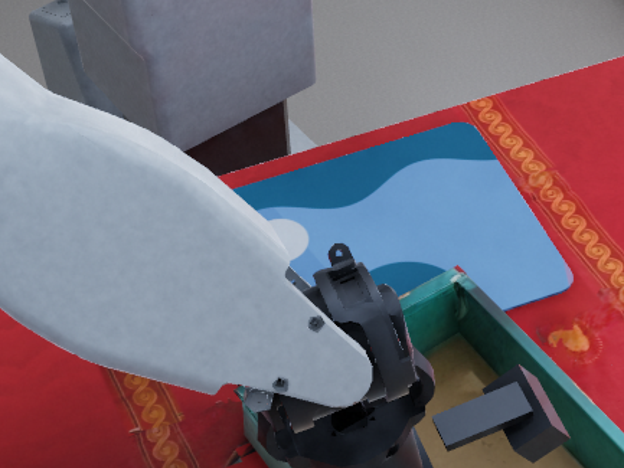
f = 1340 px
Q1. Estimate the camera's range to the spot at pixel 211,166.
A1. ~124.7 cm.

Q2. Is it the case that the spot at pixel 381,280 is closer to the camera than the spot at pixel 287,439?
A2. No.

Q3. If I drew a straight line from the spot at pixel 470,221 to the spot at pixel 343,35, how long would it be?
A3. ~136.7 cm.

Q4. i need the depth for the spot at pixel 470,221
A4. ~106.7 cm.

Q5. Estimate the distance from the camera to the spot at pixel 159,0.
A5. ~106.9 cm.

